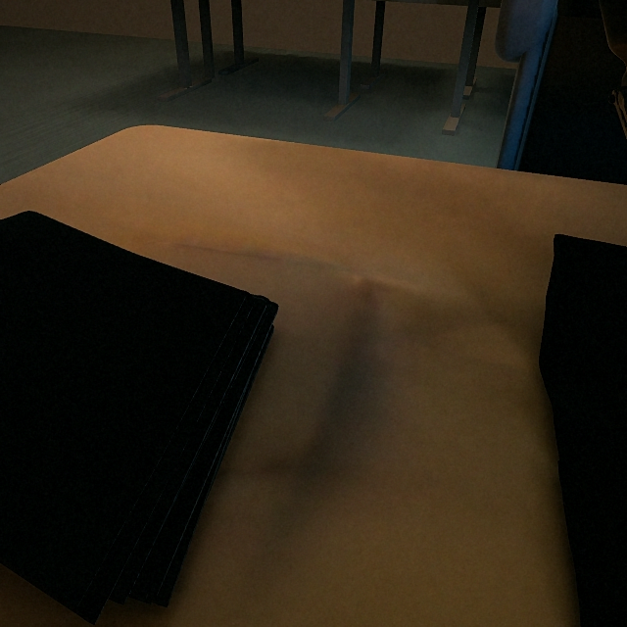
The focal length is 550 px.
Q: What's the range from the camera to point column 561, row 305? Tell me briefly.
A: Point column 561, row 305 sits about 31.6 centimetres away.
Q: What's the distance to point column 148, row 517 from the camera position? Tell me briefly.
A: Close to 19.3 centimetres.
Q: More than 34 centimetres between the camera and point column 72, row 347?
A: no
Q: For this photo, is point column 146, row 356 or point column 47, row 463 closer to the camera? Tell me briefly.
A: Point column 47, row 463 is closer.
